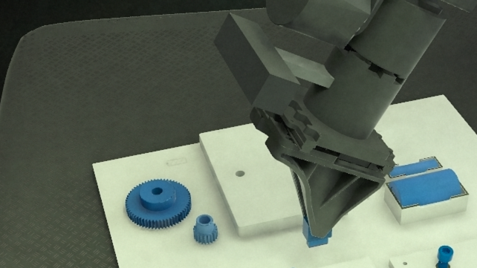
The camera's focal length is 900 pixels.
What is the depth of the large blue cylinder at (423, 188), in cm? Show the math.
Actual size ≈ 5.9 cm
Opposite edges: (395, 195), (459, 181)
Size in pixels = √((459 − 395)² + (195 − 181)²) = 66 px
Distance = focal length × actual size ÷ size in pixels = 900 × 5.9 ÷ 66 = 80.5 cm
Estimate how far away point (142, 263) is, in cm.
80.4
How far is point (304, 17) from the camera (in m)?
0.582
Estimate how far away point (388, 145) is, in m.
0.914
